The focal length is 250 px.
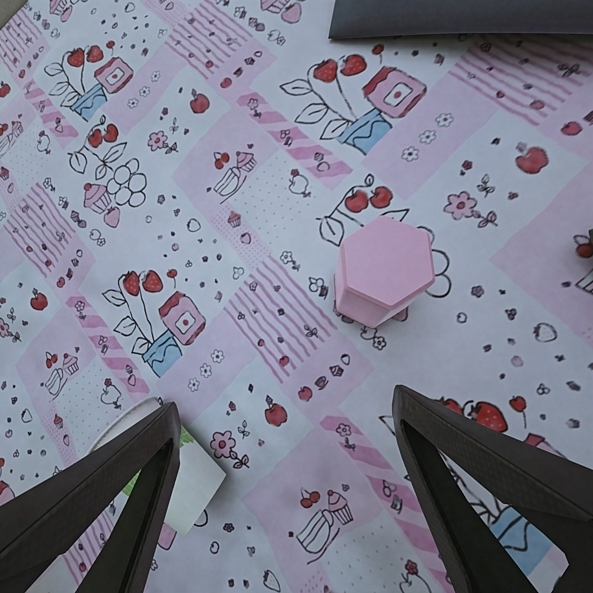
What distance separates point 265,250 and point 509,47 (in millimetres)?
309

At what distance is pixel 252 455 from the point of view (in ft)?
0.840

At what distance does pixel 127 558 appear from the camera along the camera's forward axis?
0.208ft

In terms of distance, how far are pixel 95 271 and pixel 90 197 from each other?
0.328ft

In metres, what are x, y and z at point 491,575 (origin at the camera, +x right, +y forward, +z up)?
(0.049, 0.062, -0.070)

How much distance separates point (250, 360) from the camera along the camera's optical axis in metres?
0.257

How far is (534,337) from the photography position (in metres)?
0.205

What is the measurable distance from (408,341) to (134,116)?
1.390ft

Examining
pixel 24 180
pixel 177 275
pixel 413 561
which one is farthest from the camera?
pixel 24 180

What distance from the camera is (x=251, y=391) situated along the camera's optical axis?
25.8 centimetres

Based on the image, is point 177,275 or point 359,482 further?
point 177,275

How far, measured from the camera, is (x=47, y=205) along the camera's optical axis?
0.329 metres

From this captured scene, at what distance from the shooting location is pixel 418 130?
0.802ft

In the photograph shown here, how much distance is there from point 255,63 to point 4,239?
40.9 cm

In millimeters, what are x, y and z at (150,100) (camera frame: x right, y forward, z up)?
(-189, 317, 252)

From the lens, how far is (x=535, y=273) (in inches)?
8.22

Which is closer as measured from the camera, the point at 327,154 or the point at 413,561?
the point at 413,561
